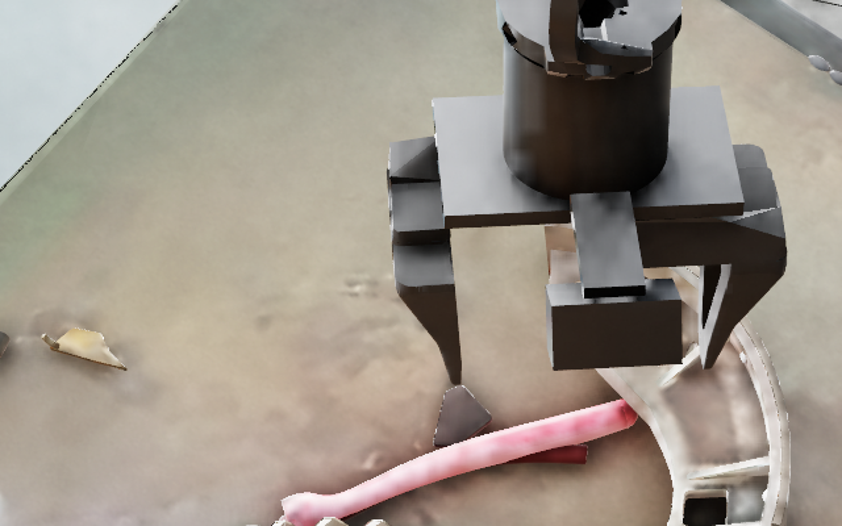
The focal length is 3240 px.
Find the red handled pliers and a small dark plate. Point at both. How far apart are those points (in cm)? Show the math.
Red handled pliers: at (562, 446), depth ≈ 131.1 cm
Small dark plate: at (466, 410), depth ≈ 132.3 cm
Offset across the image ≈ 4.1 cm
Depth offset = 132.3 - 131.1 = 1.2 cm
Distance = √(offset across the image² + depth offset²) = √(4.1² + 1.2²) = 4.3 cm
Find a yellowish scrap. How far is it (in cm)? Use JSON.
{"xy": [75, 339], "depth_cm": 134.5}
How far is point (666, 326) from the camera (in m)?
1.044
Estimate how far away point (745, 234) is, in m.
1.112
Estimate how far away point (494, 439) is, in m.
1.308
